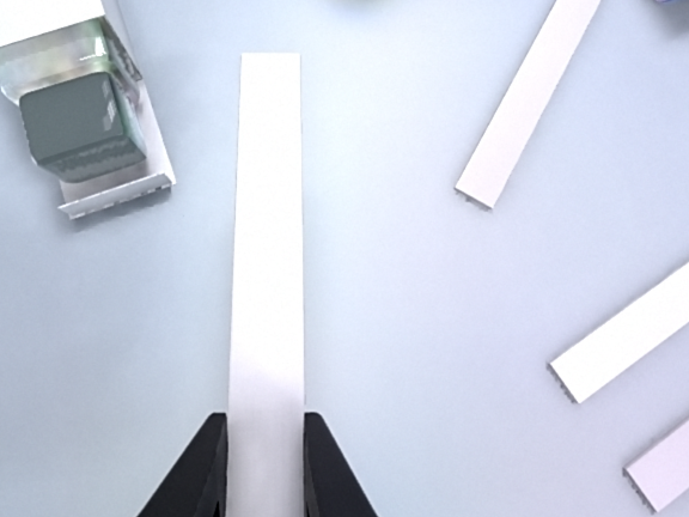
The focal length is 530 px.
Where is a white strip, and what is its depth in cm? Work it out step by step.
Location: (272, 233)
Edge pixels: (232, 296), (303, 297)
Size in the image = √((303 - 232)² + (297 - 296)²) = 71 px
True size ≈ 1.6 cm
Distance from the camera = focal length · true size / size in the image = 530 · 1.6 / 71 = 11.9 cm
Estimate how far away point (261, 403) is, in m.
0.11
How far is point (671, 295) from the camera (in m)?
0.19
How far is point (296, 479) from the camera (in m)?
0.10
